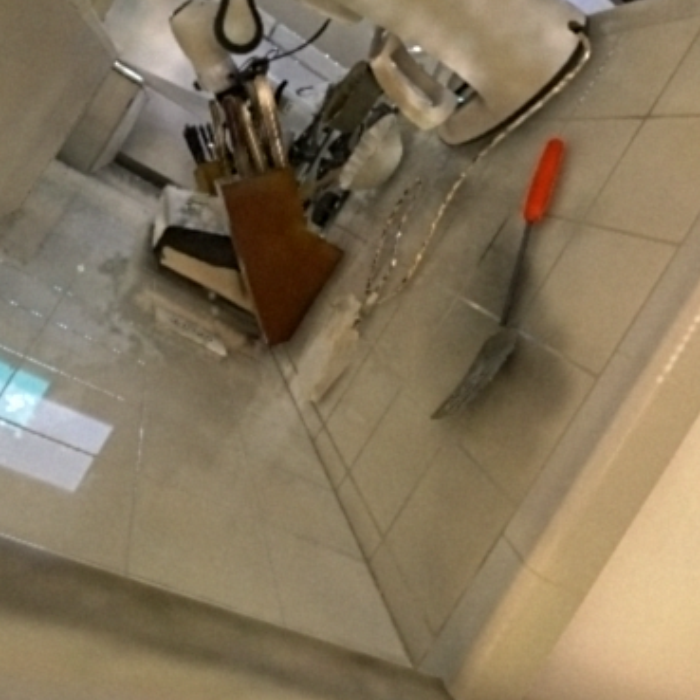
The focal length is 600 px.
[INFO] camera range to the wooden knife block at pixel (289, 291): 0.984 m
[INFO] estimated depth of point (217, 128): 0.853 m
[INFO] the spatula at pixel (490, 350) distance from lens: 0.551 m
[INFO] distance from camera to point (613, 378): 0.425 m
